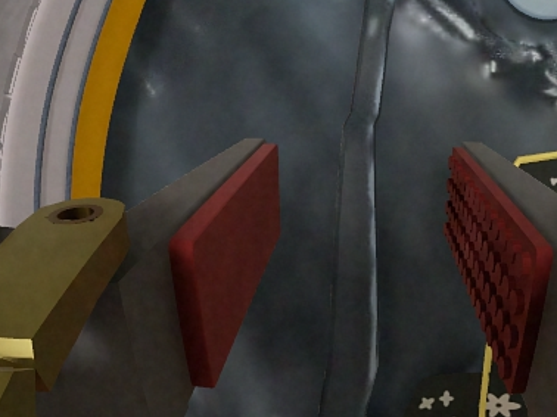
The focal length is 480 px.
Query: At what distance from the camera does the yellow sneaker at x=47, y=148 appear in cm?
Result: Around 12.8 cm
Query: From this vantage point, how far off is the black brush at x=351, y=404 in cm?
Result: Around 13.7 cm
Query: Camera-to-pixel x=548, y=330 range in cm?
Result: Around 4.7 cm
Query: How far back from the lens is pixel x=19, y=114 in cm?
Result: Around 11.9 cm
